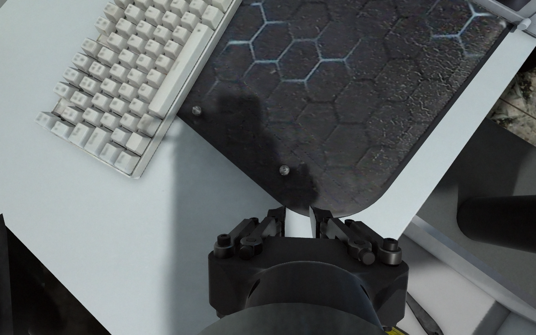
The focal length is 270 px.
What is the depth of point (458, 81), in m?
0.288
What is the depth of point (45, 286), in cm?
53.0
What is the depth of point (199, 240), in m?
0.297
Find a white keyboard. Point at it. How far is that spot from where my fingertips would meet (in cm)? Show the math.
Where the fingertips would meet: pixel (297, 209), depth: about 24.0 cm
White keyboard: pixel (104, 92), depth: about 30.2 cm
Ahead = object depth - fingertip depth = 30.2 - 24.0 = 6.2 cm
Right of the fingertips: about -21.3 cm
Down from the fingertips: about -12.3 cm
Straight-line distance = sqrt(ahead^2 + right^2 + down^2) = sqrt(6.2^2 + (-21.3)^2 + (-12.3)^2) = 25.4 cm
